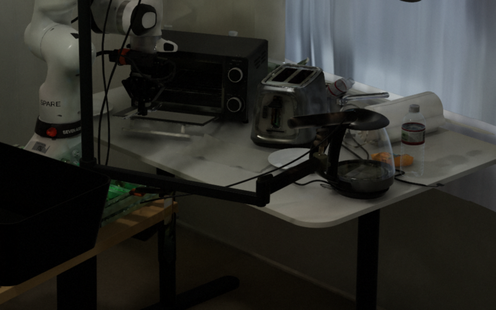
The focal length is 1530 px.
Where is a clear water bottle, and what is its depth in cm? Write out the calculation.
Location: (410, 151)
Edge pixels: (410, 177), (414, 112)
Apparent size = sqrt((414 - 410)^2 + (177 - 112)^2) = 65 px
Actual size: about 17.7 cm
Depth = focal length * actual size / apparent size = 1530 * 17.7 / 65 = 416.6 cm
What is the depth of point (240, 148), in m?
4.29
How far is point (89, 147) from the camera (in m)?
3.69
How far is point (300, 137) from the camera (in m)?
4.24
